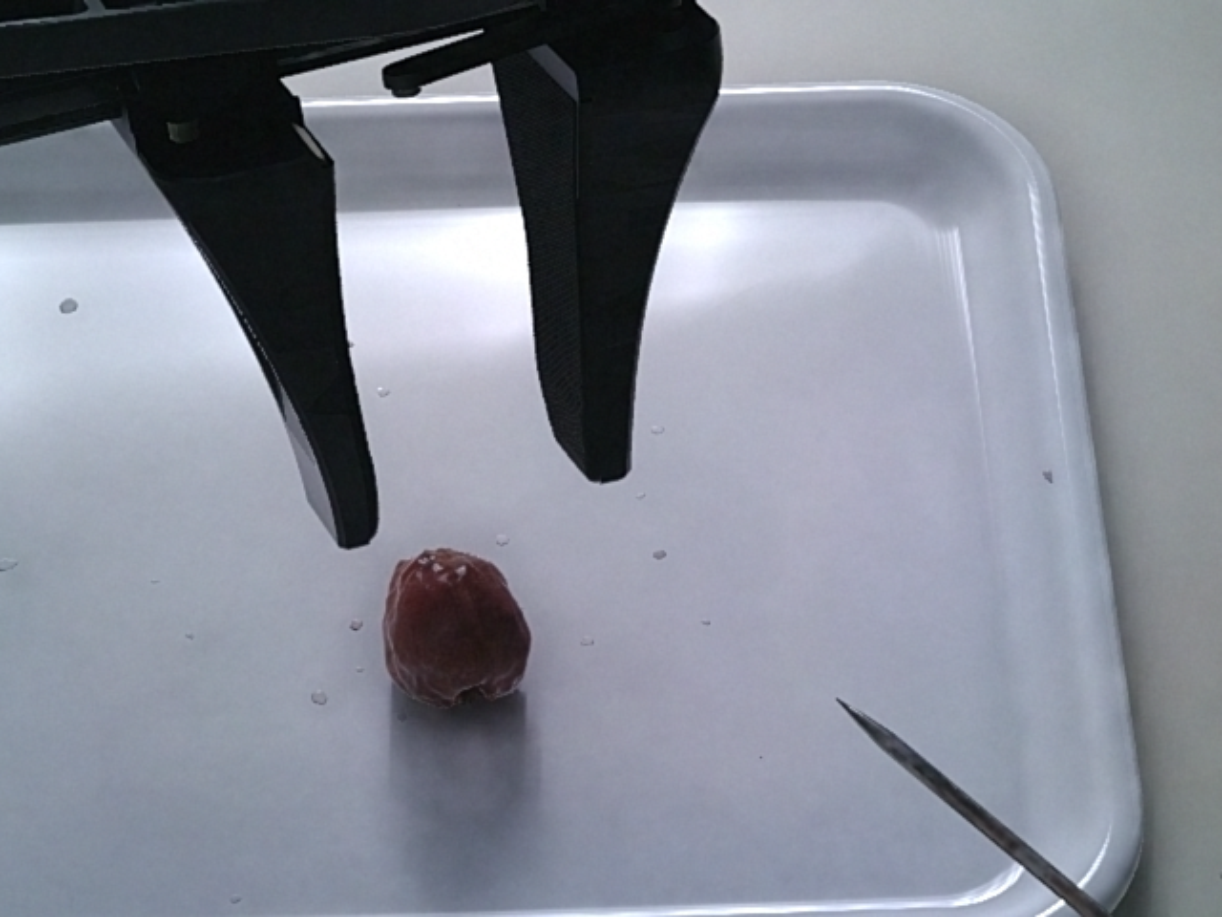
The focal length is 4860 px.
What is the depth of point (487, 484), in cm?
81.9
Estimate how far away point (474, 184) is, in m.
0.87
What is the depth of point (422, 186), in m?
0.87
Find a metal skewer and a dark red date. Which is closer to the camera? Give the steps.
Metal skewer: pixel (1068, 885), depth ≈ 61.8 cm
Dark red date: pixel (434, 648), depth ≈ 76.7 cm
Depths: 61.8 < 76.7
Closer to the camera: metal skewer
